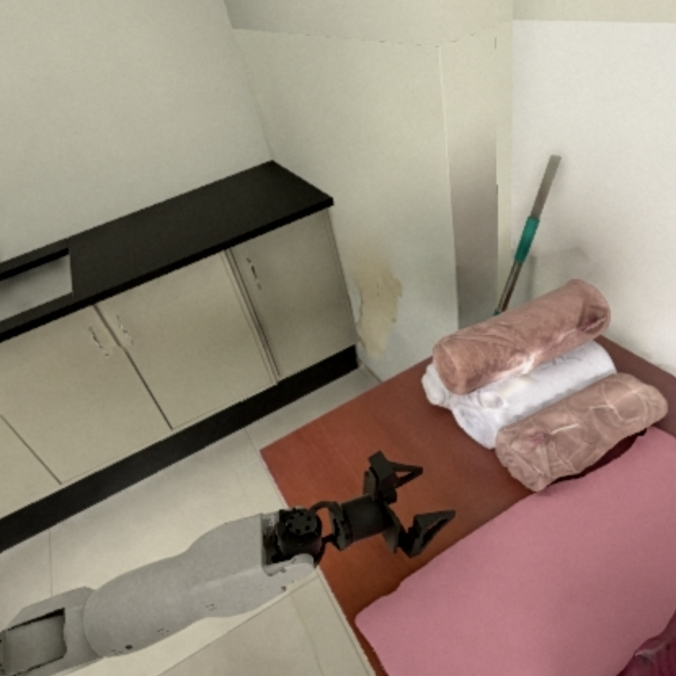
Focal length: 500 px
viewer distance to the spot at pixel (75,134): 1.89 m
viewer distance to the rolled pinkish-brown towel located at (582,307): 0.94 m
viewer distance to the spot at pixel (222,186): 2.11 m
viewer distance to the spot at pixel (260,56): 1.80 m
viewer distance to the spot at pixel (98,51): 1.80 m
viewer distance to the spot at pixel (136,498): 2.08 m
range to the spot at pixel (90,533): 2.00 m
